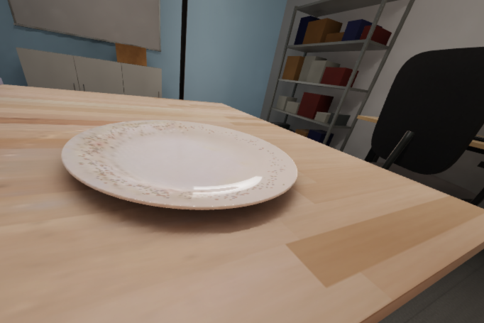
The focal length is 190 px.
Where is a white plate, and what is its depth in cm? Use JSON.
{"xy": [211, 156], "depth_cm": 25.6}
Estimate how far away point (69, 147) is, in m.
0.19
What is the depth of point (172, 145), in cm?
27.2
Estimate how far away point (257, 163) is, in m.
0.24
